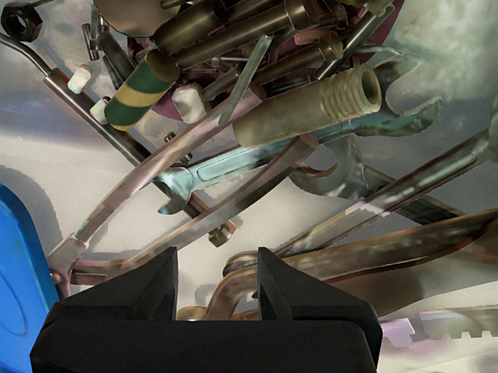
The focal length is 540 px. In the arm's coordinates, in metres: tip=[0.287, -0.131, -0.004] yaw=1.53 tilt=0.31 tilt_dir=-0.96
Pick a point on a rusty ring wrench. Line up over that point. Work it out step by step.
Rusty ring wrench: pixel (358, 252)
Where the gripper would land: (245, 191)
Gap right in the picture: about 0.052 m
Gap up in the picture: about -0.031 m
Picture right, in the arm's axes = (cos(yaw), sin(yaw)) = (cos(1.53), sin(1.53)) = (0.041, 0.999)
Picture up, in the arm's axes = (-sin(yaw), cos(yaw)) = (-0.999, 0.041)
Move = gap right * picture right + gap up * picture up = 0.052 * (0.041, 0.999) + (-0.031) * (-0.999, 0.041) = (0.033, 0.051) m
Goal = tip + move = (0.287, -0.131) + (0.033, 0.051) = (0.320, -0.080) m
Length of the move = sqrt(0.033^2 + 0.051^2) = 0.061 m
Lined up before the move (within 0.02 m)? 0.061 >= 0.02, so no
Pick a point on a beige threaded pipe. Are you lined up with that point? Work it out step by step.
Beige threaded pipe: pixel (308, 113)
Where the gripper would land: (245, 191)
Gap right in the picture: about 0.024 m
Gap up in the picture: about 0.046 m
Picture right, in the arm's axes = (cos(yaw), sin(yaw)) = (cos(1.53), sin(1.53)) = (0.041, 0.999)
Picture up, in the arm's axes = (-sin(yaw), cos(yaw)) = (-0.999, 0.041)
Move = gap right * picture right + gap up * picture up = 0.024 * (0.041, 0.999) + 0.046 * (-0.999, 0.041) = (-0.045, 0.026) m
Goal = tip + move = (0.287, -0.131) + (-0.045, 0.026) = (0.242, -0.105) m
Length of the move = sqrt((-0.045)^2 + 0.026^2) = 0.052 m
Lined up (within 0.02 m)? 0.052 >= 0.02, so no
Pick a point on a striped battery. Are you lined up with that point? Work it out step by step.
Striped battery: pixel (118, 110)
Where the gripper would land: (245, 191)
Gap right in the picture: about -0.049 m
Gap up in the picture: about 0.035 m
Picture right, in the arm's axes = (cos(yaw), sin(yaw)) = (cos(1.53), sin(1.53)) = (0.041, 0.999)
Picture up, in the arm's axes = (-sin(yaw), cos(yaw)) = (-0.999, 0.041)
Move = gap right * picture right + gap up * picture up = -0.049 * (0.041, 0.999) + 0.035 * (-0.999, 0.041) = (-0.037, -0.048) m
Goal = tip + move = (0.287, -0.131) + (-0.037, -0.048) = (0.250, -0.179) m
Length of the move = sqrt((-0.037)^2 + (-0.048)^2) = 0.061 m
Lined up (within 0.02 m)? 0.061 >= 0.02, so no
